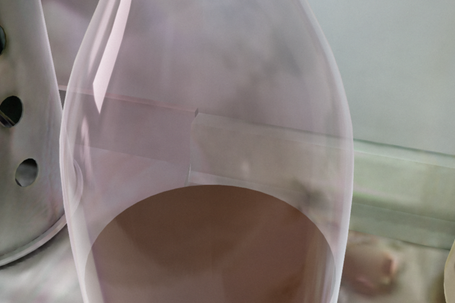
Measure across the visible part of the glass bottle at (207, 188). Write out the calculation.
Actual size ≈ 6.0 cm
Edge pixels: (62, 188), (353, 188)
Size in the image = 353 − 62 = 291 px
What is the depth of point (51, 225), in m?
0.284
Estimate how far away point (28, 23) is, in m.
0.234
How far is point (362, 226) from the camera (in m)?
0.280
